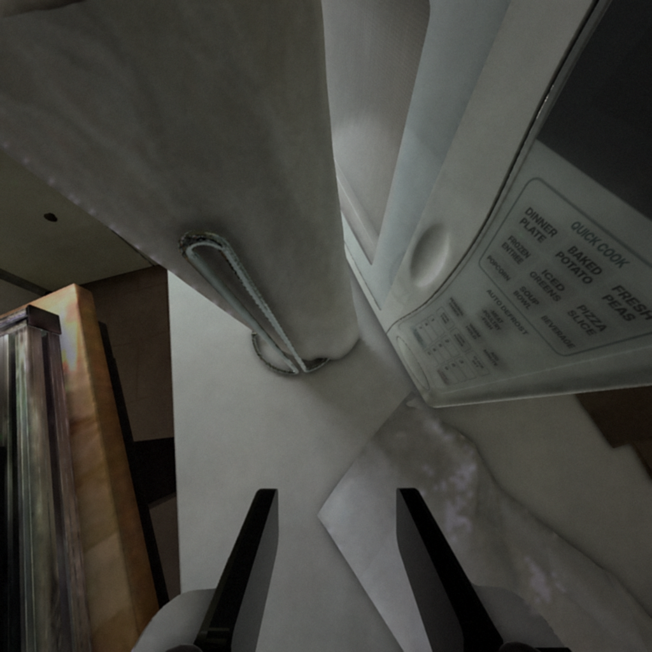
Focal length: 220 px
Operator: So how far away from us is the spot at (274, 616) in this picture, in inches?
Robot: 7.9 in
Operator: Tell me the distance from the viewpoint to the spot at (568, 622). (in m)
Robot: 0.158 m
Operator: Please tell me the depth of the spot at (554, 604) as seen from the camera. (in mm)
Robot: 165 mm
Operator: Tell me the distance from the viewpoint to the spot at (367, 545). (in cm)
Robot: 19.8 cm
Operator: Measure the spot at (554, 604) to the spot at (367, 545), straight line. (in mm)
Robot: 141 mm
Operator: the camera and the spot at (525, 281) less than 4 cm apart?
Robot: no
